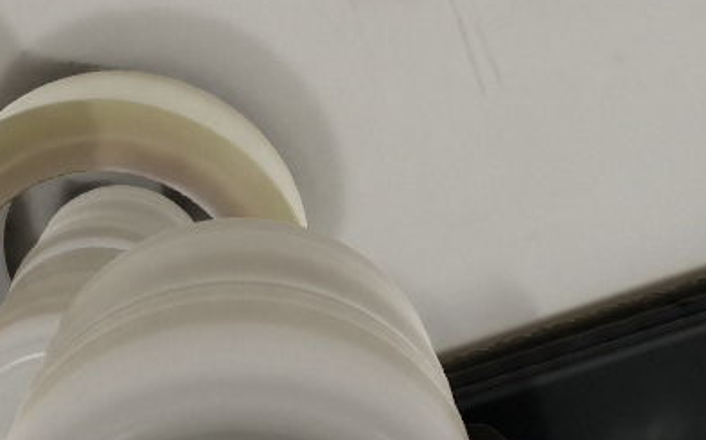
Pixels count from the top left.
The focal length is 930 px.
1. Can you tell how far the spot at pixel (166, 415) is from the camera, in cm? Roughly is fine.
Approximately 8 cm.
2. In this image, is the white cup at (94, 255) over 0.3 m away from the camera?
nope
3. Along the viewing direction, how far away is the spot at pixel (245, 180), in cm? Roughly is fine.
It's 24 cm away.
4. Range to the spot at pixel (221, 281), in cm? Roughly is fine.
Depth: 10 cm.
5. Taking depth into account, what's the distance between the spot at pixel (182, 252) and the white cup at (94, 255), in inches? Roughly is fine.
roughly 5 in
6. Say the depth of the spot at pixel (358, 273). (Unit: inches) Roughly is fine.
It's 4 in away.
